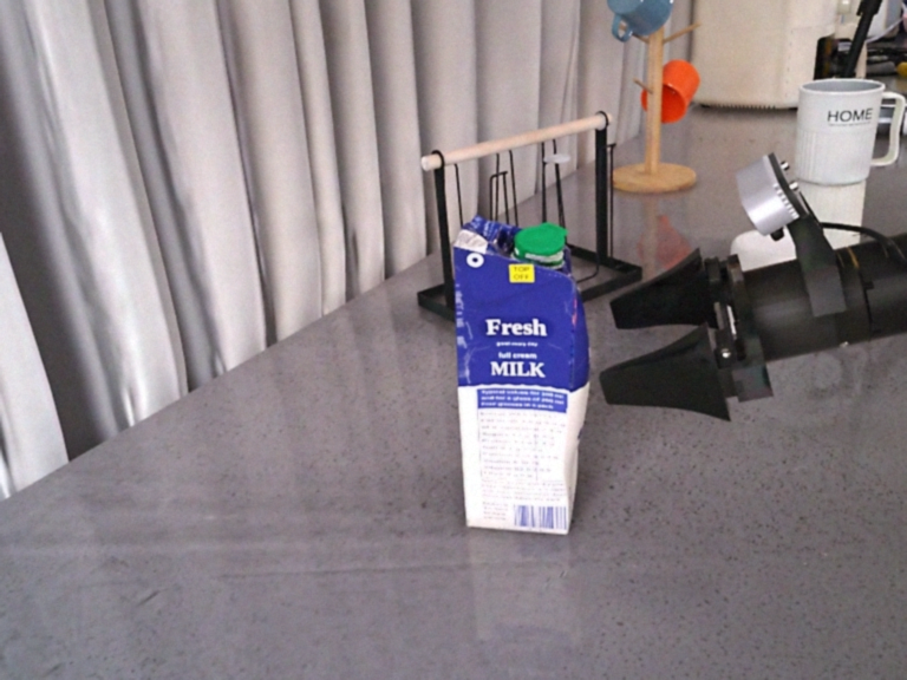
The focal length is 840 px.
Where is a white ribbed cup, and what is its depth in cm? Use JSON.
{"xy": [846, 145], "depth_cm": 86.6}
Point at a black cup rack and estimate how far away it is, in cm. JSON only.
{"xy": [537, 135], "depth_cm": 86.7}
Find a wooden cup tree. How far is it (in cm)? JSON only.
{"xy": [641, 177], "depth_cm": 128.6}
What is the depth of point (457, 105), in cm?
105.6
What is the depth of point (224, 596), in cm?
52.9
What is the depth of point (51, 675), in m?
0.480
